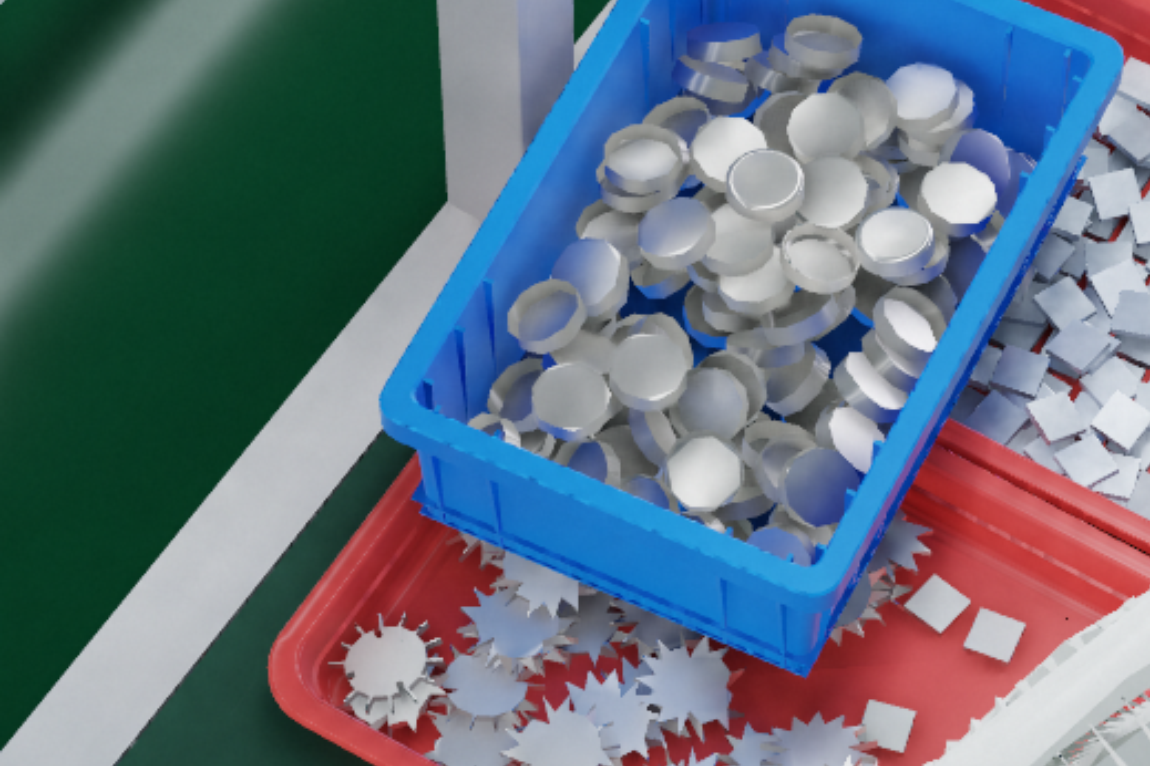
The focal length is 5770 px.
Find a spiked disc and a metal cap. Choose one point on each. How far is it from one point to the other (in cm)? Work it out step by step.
Spiked disc: at (399, 654), depth ≈ 231.3 cm
Metal cap: at (909, 249), depth ≈ 231.4 cm
Gap in the image plane ≈ 26.1 cm
Depth gap = 231.4 − 231.3 = 0.1 cm
Straight-line distance = √(gap in the image plane² + depth gap²) = √(26.1² + 0.1²) = 26.1 cm
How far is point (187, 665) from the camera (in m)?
2.33
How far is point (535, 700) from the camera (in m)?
2.32
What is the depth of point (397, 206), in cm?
244.3
